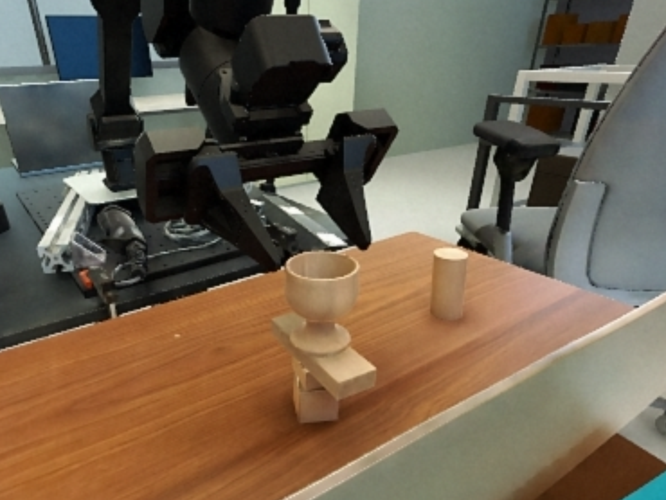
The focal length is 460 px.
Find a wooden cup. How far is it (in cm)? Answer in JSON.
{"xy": [335, 286], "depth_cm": 27.4}
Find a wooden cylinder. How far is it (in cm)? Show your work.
Position in the image: (450, 281)
Edges: (445, 319), (451, 248)
Span in pixels = √((451 - 445)² + (319 - 248)²) = 71 px
Physical span ≈ 7.0 cm
Depth = focal length × physical span / span in pixels = 460 × 7.0 / 71 = 45.4 cm
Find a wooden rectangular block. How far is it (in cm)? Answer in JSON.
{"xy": [335, 369], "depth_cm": 29.1}
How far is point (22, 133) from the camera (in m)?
1.129
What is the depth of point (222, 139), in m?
0.323
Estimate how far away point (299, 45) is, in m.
0.264
